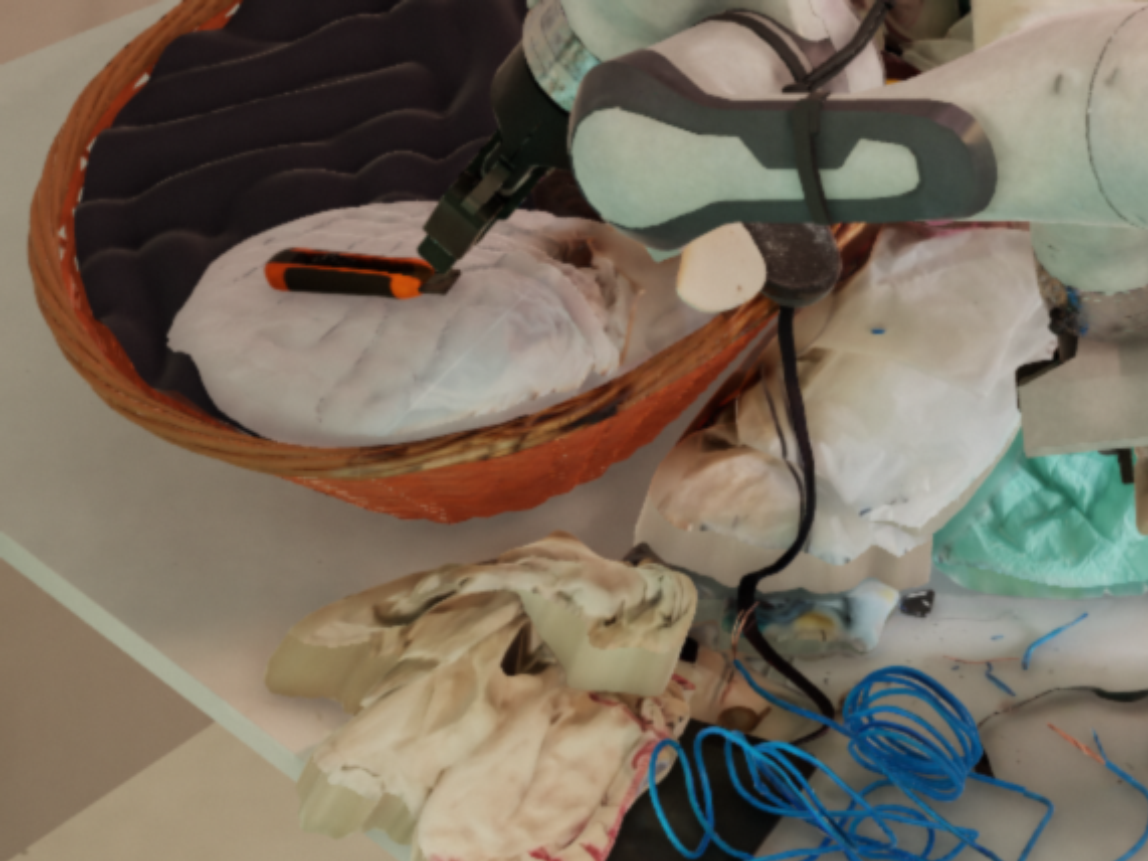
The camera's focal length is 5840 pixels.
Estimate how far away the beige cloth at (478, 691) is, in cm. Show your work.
True size ≈ 20.7 cm
Edge pixels: (395, 842), (568, 531)
Size in the image = √((568 - 395)² + (842 - 531)²) = 356 px
Distance = focal length × true size / size in the image = 5840 × 20.7 / 356 = 339.6 cm
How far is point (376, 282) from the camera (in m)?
3.336
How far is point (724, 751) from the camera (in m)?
3.413
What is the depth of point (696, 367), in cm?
339.6
